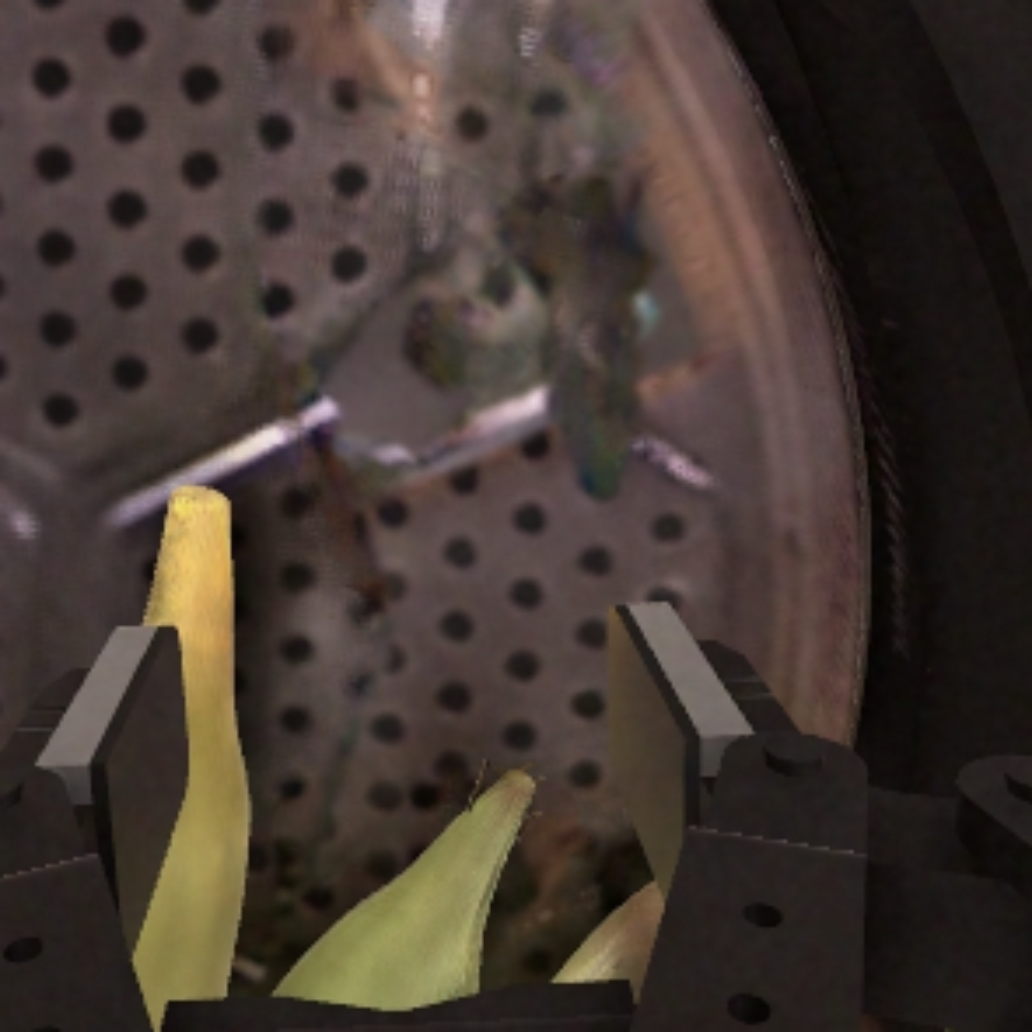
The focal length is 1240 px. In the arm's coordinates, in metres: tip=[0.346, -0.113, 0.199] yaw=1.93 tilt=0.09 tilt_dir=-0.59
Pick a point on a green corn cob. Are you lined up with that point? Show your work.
Green corn cob: pixel (386, 946)
Going straight down, the gripper lands at: (431, 434)
Offset right in the picture ≈ -0.011 m
Offset up in the picture ≈ -0.095 m
Picture right, in the arm's axes = (cos(yaw), sin(yaw)) = (cos(1.93), sin(1.93)) = (-0.352, 0.936)
Picture up, in the arm's axes = (-sin(yaw), cos(yaw)) = (-0.936, -0.352)
Move = offset right × picture right + offset up × picture up = -0.011 × (-0.352, 0.936) + (-0.095) × (-0.936, -0.352) = (0.093, 0.023) m
New position = tip + move = (0.346, -0.113) + (0.093, 0.023) = (0.439, -0.090) m
Length of the move = √(0.093² + 0.023²) = 0.096 m
Lined up (within 0.02 m)? 0.096 ≥ 0.02, so no
